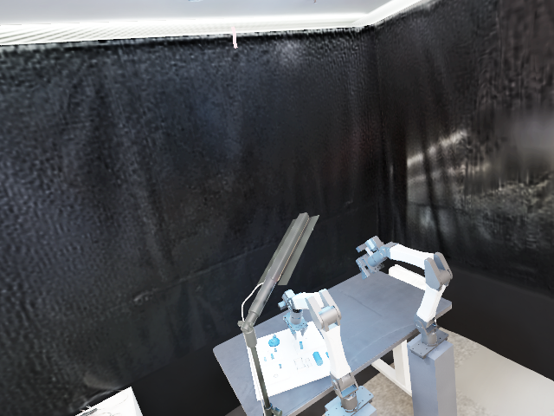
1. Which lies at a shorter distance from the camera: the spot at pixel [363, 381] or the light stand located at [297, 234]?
the light stand located at [297, 234]
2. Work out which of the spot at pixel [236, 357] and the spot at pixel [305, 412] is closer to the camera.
the spot at pixel [236, 357]
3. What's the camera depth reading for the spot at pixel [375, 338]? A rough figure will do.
1.5 m
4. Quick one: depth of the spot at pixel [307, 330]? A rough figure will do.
1.7 m
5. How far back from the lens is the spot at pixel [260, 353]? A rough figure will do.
1.6 m
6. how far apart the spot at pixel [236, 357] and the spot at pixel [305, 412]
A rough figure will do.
0.8 m
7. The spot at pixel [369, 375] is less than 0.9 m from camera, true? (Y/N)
N
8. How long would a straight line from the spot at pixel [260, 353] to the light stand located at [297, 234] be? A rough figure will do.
0.7 m
